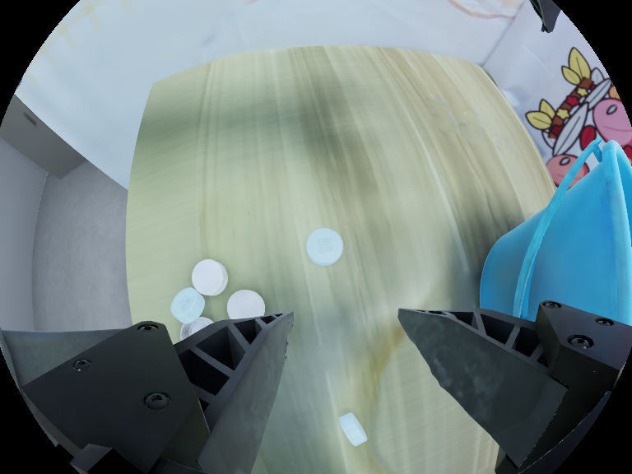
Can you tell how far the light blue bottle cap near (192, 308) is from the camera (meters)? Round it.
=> 0.17 m, roughly.
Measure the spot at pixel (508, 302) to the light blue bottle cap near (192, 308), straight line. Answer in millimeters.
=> About 275 mm apart.
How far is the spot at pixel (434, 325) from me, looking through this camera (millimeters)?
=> Depth: 65 mm.
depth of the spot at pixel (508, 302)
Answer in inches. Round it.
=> Looks like 6 in.
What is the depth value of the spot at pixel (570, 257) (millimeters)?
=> 83 mm or so.
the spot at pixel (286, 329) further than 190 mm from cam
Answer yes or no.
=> No.
